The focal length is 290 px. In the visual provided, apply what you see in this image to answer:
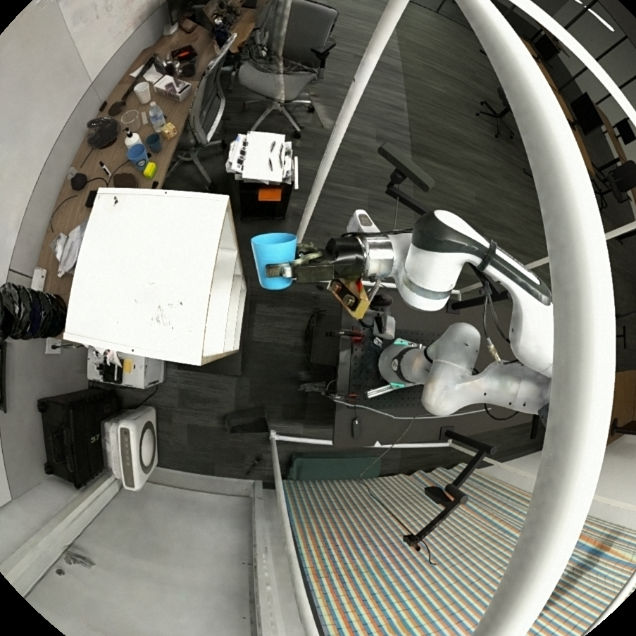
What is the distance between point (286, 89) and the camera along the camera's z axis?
1.54m

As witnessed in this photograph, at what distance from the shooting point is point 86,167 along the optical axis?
1026mm

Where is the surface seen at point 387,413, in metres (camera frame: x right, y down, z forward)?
(0.262, 0.366, 1.043)

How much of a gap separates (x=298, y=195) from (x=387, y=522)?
2148 mm

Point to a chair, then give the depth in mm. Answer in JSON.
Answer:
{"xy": [201, 111], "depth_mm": 1173}

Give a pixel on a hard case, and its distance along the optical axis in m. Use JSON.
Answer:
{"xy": [83, 440], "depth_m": 1.129}

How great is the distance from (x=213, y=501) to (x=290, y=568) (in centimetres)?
118.7

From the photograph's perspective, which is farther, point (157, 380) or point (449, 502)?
point (157, 380)

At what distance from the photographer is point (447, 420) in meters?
1.09

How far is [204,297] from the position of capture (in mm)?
471

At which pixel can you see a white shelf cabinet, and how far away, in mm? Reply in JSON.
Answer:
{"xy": [177, 270], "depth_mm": 465}

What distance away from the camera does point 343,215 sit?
2051mm

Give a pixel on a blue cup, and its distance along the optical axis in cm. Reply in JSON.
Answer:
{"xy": [266, 244], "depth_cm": 43.3}

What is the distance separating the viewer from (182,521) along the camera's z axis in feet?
4.08

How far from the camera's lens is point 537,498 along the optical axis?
0.09 m

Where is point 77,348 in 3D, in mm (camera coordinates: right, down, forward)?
(-1540, 215, 1409)

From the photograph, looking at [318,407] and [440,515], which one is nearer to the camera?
[440,515]

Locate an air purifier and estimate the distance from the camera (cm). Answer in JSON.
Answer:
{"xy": [133, 437], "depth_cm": 121.3}

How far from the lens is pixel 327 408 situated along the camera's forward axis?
1.90 meters

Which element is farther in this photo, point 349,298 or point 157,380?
point 157,380

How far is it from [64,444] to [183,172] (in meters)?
1.95

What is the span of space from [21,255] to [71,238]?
1.015 ft
